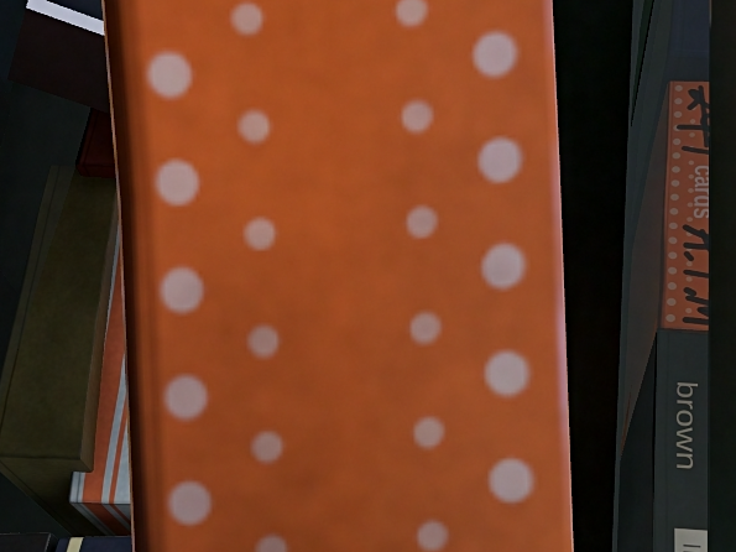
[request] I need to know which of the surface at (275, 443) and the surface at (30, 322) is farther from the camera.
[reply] The surface at (30, 322).
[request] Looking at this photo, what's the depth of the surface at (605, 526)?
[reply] 45.8 cm.
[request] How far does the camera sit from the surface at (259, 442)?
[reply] 6.9 cm.
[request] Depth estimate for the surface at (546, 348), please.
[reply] 6.9 cm.
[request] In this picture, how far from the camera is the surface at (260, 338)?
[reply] 6.8 cm.
